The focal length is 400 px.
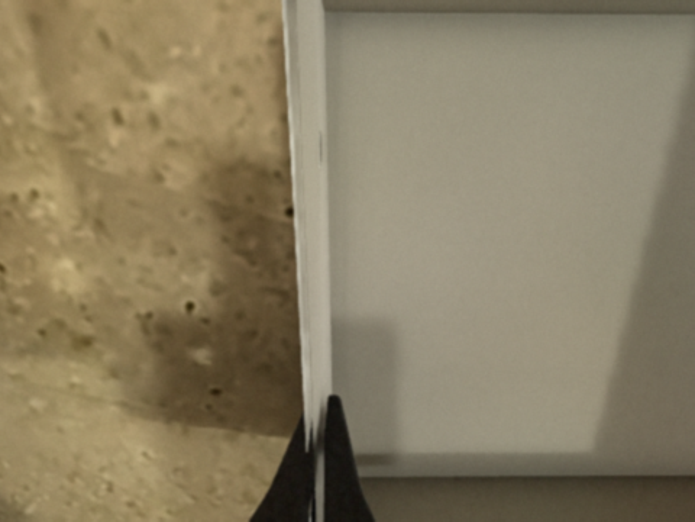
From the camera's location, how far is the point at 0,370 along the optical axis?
19.2 cm

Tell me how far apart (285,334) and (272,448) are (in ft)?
0.22

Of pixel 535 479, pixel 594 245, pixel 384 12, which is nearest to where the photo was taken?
pixel 384 12

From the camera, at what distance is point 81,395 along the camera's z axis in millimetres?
197

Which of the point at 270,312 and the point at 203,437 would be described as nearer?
the point at 270,312

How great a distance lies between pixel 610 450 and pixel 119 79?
26.1 centimetres

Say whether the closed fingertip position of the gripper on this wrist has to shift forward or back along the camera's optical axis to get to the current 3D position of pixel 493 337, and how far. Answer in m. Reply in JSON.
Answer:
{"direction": "forward", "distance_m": 0.044}

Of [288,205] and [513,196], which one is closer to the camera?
[513,196]

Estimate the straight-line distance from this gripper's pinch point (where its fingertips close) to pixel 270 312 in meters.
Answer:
0.08

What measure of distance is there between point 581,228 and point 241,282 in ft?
0.46

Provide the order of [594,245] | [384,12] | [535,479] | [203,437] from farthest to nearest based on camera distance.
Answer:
1. [203,437]
2. [535,479]
3. [594,245]
4. [384,12]

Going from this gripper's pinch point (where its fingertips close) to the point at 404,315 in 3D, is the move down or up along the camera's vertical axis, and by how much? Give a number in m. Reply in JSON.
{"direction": "up", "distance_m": 0.021}

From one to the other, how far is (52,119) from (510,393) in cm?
21.8

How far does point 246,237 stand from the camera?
17.3 centimetres

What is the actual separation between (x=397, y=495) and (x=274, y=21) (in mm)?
202

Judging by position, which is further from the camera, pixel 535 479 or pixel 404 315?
pixel 535 479

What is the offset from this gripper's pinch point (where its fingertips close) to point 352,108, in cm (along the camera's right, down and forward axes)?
(0.8, -9.4, 1.5)

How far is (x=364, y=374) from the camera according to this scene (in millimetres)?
167

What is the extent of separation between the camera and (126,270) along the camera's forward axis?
6.98 inches

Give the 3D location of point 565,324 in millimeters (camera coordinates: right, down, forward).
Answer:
(88, 25, 159)

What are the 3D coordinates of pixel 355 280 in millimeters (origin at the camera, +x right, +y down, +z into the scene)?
(3, 8, 153)

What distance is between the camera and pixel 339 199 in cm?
14.2

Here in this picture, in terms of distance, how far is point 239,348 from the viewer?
19.0cm

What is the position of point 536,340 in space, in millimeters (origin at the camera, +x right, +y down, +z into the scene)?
(77, 32, 161)

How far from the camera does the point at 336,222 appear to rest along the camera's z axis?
0.14m

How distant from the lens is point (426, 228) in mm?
146

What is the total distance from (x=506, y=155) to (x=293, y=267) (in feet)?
0.32
